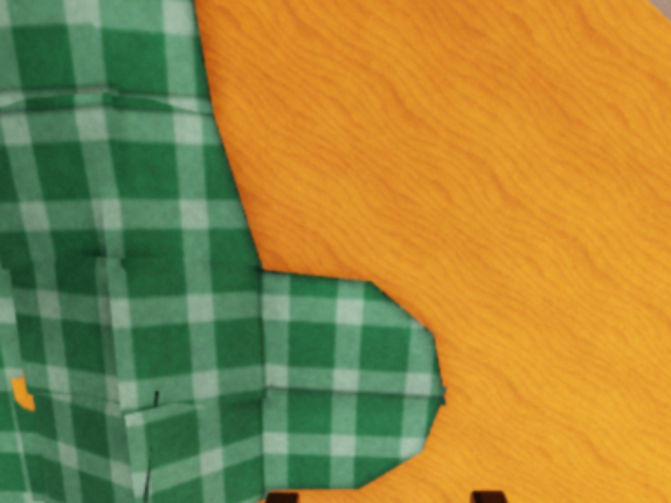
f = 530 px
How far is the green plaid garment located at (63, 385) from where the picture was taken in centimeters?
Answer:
The distance between the lens and the green plaid garment located at (63, 385) is 27.9 centimetres.
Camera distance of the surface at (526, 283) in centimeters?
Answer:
The image puts the surface at (526, 283) at a depth of 28.0 centimetres.
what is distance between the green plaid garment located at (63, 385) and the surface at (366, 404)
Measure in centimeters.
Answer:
The Euclidean distance from the green plaid garment located at (63, 385) to the surface at (366, 404) measures 16.1 centimetres.
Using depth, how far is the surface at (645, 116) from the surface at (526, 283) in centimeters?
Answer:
The vector from the surface at (645, 116) to the surface at (526, 283) has a length of 9.8 centimetres.
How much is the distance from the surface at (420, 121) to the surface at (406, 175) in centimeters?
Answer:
Measured point to point, the surface at (420, 121) and the surface at (406, 175) are 2.6 centimetres apart.
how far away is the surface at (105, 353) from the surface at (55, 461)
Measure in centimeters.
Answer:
As the crow flies, the surface at (55, 461) to the surface at (105, 353) is 8.4 centimetres.
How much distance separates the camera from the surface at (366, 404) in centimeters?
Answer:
The camera's distance to the surface at (366, 404) comes out to 29.1 centimetres.
